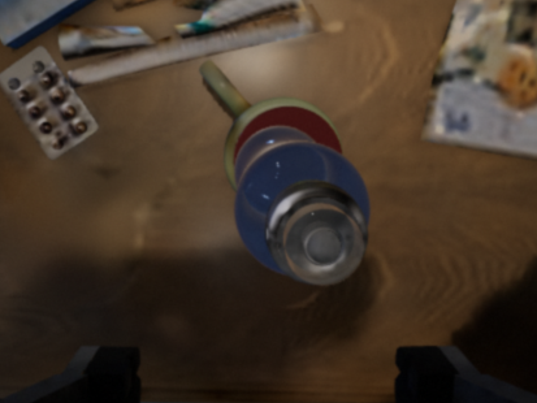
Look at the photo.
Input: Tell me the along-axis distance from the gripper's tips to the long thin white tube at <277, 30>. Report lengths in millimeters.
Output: Close to 371 millimeters.
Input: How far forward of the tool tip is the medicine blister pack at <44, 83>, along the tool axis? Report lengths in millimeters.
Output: 369 millimeters forward.
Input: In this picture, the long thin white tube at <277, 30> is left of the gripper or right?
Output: Right, as far as I can tell.
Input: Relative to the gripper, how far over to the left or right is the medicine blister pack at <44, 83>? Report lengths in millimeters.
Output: I'd say 198 millimeters to the left.
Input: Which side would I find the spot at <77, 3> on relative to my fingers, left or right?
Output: Left for the spot at <77, 3>.
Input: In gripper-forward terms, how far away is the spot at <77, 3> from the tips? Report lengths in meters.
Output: Around 0.355 meters forward.
